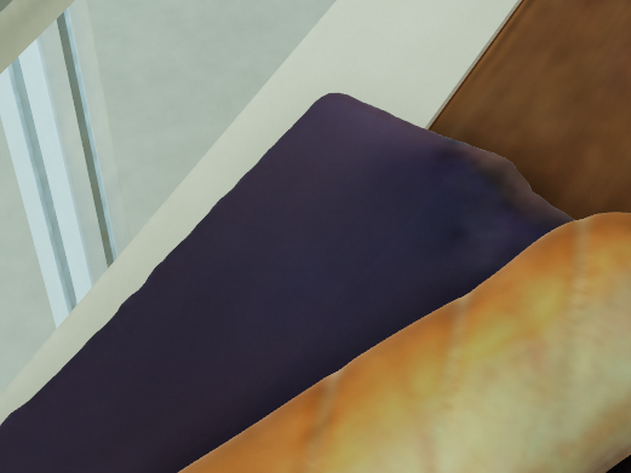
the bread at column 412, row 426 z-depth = 18.4cm
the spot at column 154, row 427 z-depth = 21.6cm
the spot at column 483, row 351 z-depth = 19.2cm
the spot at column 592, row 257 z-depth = 20.2cm
